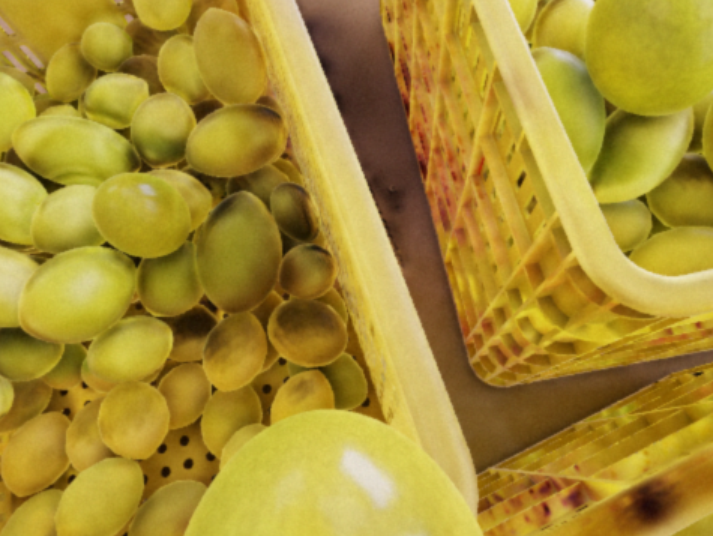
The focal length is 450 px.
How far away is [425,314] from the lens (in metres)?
0.42

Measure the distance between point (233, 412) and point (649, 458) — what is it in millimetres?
269

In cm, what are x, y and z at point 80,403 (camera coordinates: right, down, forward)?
(-24.4, 12.0, 39.7)

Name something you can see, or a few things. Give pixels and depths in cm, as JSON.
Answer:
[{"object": "round yellow-green fruit", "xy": [667, 50], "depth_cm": 18.7}, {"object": "plump lemon", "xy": [74, 286], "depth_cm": 28.7}]

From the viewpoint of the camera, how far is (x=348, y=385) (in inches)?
13.67

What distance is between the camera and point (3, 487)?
14.47 inches

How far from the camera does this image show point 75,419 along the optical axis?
1.143 feet

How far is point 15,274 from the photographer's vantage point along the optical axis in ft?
1.01

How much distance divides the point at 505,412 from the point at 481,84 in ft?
0.89

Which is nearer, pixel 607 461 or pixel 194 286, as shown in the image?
pixel 607 461

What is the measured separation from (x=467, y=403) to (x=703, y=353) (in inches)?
8.40

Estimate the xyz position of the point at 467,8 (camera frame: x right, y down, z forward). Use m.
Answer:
(0.056, -0.131, 0.230)

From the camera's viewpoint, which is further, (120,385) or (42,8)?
(42,8)

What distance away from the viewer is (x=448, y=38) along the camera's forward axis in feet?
0.91

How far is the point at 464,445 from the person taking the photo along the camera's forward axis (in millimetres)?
136

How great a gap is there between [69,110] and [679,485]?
1.520 ft

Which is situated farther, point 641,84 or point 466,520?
point 641,84

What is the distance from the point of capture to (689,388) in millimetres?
302
